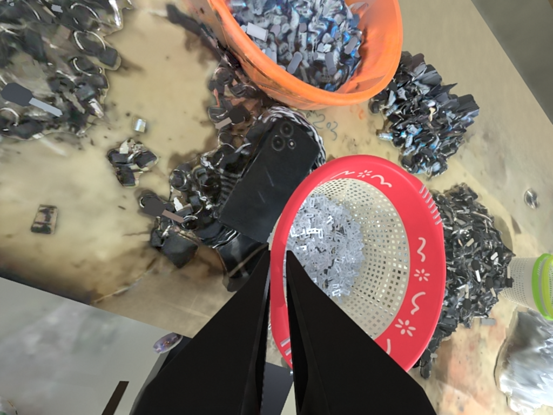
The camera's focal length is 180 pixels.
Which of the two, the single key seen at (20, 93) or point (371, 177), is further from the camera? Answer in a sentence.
That's the single key seen at (20, 93).

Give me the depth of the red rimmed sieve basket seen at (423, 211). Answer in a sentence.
I'd estimate 15.3 centimeters.

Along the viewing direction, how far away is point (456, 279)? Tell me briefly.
36.0 centimeters or so.

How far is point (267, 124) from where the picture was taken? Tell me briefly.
Looks like 25.0 centimeters.

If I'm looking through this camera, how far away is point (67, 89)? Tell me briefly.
20.6 centimeters.

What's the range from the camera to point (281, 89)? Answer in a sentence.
I'd say 25.6 centimeters.

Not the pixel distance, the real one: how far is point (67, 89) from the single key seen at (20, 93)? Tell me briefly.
roughly 3.6 centimeters

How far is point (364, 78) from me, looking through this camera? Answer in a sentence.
Its depth is about 32.8 centimeters.

